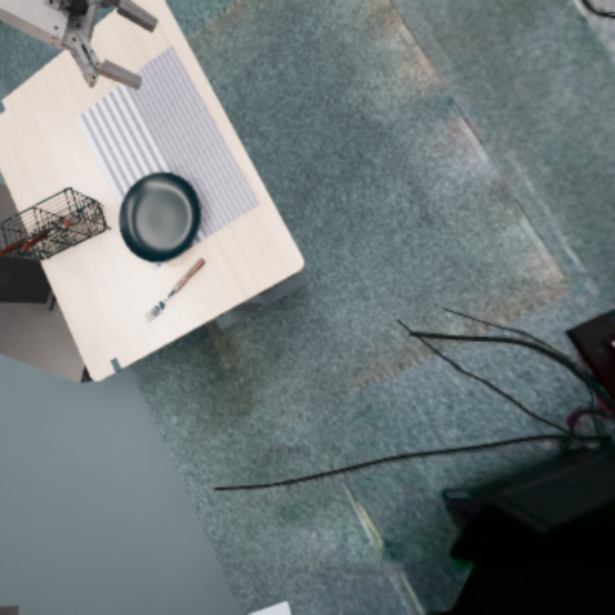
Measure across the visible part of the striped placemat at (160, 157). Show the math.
Actual size ≈ 29.7 cm
Opposite edges: (111, 185), (216, 126)
Size in the image = √((216 - 111)² + (185 - 126)²) = 120 px
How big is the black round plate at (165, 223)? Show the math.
Actual size ≈ 21.1 cm
Opposite edges: (159, 172), (159, 262)
Size in the image = 262 - 172 = 90 px
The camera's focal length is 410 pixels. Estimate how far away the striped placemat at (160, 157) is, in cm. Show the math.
Depth = focal length × actual size / size in the image = 410 × 29.7 / 120 = 101.5 cm
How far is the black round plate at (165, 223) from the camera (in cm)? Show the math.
Depth = focal length × actual size / size in the image = 410 × 21.1 / 90 = 96.1 cm
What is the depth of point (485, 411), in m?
1.39
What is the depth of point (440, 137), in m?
1.43
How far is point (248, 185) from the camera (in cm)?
91.5
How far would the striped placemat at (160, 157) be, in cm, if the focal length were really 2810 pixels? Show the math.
Depth = focal length × actual size / size in the image = 2810 × 29.7 / 120 = 695.5 cm
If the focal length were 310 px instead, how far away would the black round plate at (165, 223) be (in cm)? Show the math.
Depth = focal length × actual size / size in the image = 310 × 21.1 / 90 = 72.7 cm
